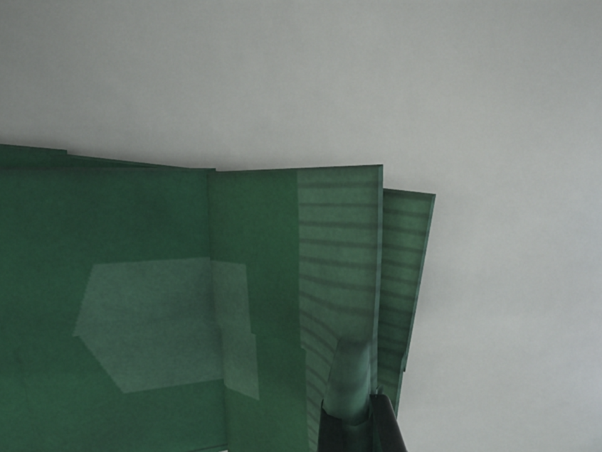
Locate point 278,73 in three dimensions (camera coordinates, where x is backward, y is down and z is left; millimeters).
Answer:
(-124, -71, 9)

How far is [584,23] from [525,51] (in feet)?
0.142

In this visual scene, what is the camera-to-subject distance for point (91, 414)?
0.464 ft

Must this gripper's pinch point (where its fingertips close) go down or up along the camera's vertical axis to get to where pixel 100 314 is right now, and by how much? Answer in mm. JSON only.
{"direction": "up", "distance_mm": 26}

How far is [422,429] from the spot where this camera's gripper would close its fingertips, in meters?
0.154

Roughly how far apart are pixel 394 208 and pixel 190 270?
98 millimetres

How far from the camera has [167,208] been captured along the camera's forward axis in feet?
0.410

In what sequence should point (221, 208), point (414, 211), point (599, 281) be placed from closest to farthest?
point (414, 211) < point (221, 208) < point (599, 281)

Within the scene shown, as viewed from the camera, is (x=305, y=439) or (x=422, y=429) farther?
(x=422, y=429)

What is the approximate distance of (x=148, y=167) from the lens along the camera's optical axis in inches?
4.82

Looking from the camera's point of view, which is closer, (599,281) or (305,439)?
(305,439)

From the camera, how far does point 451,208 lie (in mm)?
148

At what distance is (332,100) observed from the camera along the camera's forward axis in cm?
12.9

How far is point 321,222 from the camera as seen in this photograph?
0.326ft

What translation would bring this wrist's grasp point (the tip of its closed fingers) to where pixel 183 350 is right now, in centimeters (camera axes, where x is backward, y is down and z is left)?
(-5.5, -0.5, 7.4)

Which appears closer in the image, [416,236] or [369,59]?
[416,236]

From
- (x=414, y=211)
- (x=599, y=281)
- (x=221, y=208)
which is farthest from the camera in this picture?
(x=599, y=281)

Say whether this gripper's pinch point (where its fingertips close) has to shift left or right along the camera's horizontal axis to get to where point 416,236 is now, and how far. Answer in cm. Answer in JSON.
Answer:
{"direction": "right", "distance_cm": 2.8}

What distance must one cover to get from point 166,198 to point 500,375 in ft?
0.839

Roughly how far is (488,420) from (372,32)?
0.941ft

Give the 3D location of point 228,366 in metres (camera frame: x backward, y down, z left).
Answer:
(-0.138, 0.070, 0.034)

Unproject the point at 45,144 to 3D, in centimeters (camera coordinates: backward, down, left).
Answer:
(-12.4, -3.3, 10.2)

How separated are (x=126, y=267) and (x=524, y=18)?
23.8 cm

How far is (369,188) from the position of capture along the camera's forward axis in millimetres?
88

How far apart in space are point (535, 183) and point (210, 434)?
9.56 inches

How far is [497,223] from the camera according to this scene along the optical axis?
154 mm

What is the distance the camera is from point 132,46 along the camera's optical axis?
0.118 meters
